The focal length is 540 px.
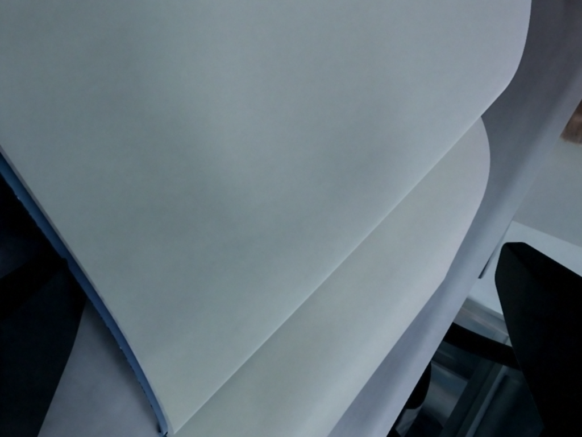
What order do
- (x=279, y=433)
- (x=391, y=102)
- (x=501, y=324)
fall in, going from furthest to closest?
(x=501, y=324)
(x=279, y=433)
(x=391, y=102)

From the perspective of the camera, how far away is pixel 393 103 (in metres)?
0.17

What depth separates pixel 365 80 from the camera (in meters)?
0.15

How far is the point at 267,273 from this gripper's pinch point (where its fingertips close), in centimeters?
3.1

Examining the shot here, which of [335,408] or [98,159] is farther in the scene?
[335,408]

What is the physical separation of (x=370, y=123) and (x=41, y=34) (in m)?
0.10

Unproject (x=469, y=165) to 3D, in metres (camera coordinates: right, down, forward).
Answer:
(0.091, -0.027, 0.276)

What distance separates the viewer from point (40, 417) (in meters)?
0.10

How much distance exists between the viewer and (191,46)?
0.11m

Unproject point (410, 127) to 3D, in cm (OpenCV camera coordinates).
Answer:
(4.0, -3.0, 18.1)

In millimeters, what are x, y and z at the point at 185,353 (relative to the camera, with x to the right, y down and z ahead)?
(-26, 34, 135)

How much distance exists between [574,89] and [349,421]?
1.454ft

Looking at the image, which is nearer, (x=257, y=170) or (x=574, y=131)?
(x=257, y=170)

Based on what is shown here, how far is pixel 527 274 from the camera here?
0.327 ft

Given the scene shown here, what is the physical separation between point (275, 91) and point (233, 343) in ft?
0.23

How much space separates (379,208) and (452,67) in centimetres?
5.6

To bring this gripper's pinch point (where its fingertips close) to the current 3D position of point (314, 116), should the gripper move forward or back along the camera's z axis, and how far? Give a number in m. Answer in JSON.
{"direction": "forward", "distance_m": 0.024}

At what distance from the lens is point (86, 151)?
97mm

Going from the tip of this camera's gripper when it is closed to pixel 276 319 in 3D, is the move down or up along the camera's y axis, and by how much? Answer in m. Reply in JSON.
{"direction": "down", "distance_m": 0.022}

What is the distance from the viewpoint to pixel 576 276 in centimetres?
9.6

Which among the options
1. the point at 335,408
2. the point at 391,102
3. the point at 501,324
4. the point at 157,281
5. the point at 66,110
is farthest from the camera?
the point at 501,324

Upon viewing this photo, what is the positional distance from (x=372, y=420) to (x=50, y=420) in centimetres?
35.1

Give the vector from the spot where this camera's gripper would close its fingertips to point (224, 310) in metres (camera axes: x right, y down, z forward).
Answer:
(-0.017, 0.014, 0.023)

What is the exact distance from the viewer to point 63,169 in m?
0.10

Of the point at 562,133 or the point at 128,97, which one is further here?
the point at 562,133

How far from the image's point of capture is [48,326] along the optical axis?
9.7 cm

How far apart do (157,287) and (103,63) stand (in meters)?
0.05
